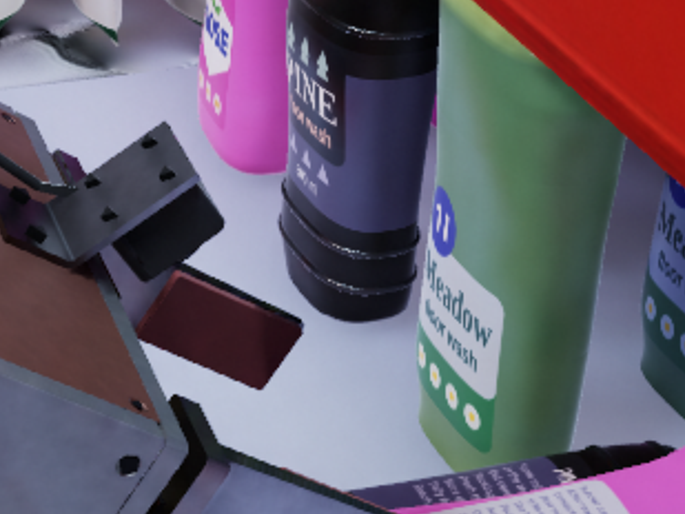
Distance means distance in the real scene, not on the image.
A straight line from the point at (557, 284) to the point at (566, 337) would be 0.022 meters long.
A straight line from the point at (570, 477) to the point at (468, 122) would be 0.117 meters long.
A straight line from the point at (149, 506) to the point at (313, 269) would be 0.393 meters long.
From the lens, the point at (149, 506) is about 0.428 meters away.
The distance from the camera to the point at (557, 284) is 0.677 meters.
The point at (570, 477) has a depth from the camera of 0.659 meters.
